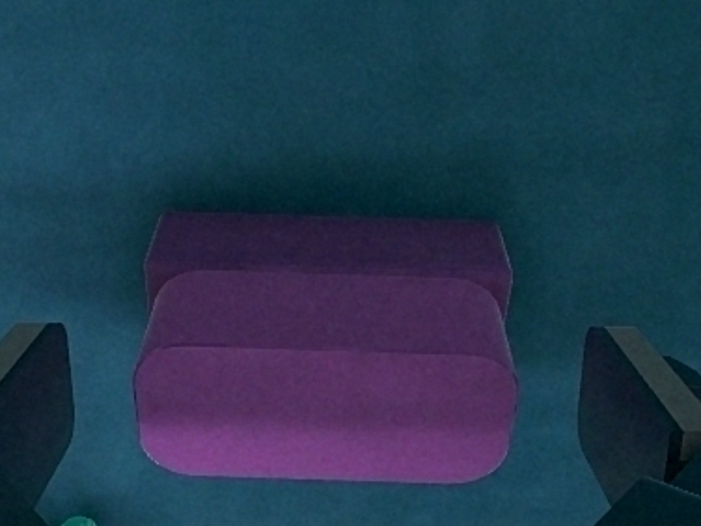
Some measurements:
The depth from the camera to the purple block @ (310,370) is 5 inches.
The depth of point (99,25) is 6 inches.
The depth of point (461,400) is 6 inches.
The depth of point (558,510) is 8 inches.
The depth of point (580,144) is 6 inches.
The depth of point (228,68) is 6 inches.
